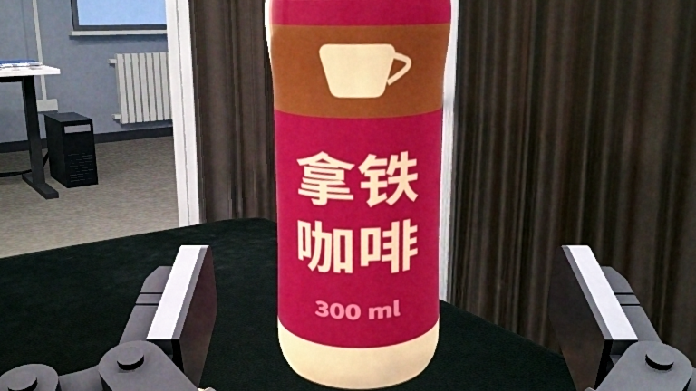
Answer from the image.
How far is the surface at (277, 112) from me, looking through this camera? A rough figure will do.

approx. 0.23 meters

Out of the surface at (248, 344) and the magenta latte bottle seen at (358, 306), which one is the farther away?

the surface at (248, 344)

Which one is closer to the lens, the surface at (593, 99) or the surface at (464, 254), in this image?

the surface at (593, 99)

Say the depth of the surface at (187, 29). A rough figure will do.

approx. 1.26 meters

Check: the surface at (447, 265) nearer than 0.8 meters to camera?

no

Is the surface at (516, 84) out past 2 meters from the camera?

no

